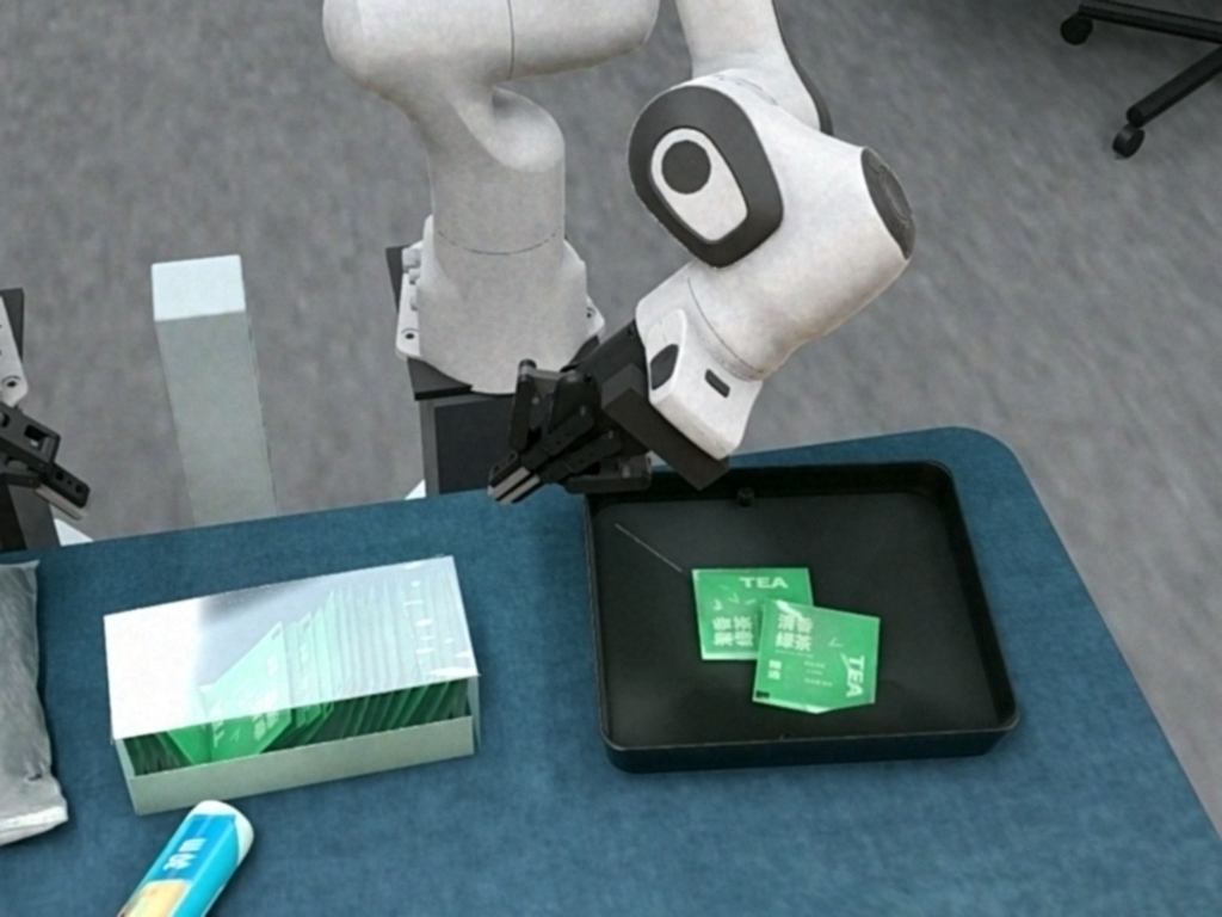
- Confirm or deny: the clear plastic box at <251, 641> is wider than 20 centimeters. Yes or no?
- no
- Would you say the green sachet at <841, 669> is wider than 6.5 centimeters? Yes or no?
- yes
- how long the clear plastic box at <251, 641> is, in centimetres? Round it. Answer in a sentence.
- The real-world length of the clear plastic box at <251, 641> comes to approximately 24 centimeters.
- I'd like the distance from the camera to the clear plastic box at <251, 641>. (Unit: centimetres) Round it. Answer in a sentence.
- From the viewpoint of this photo, the clear plastic box at <251, 641> is 118 centimeters away.
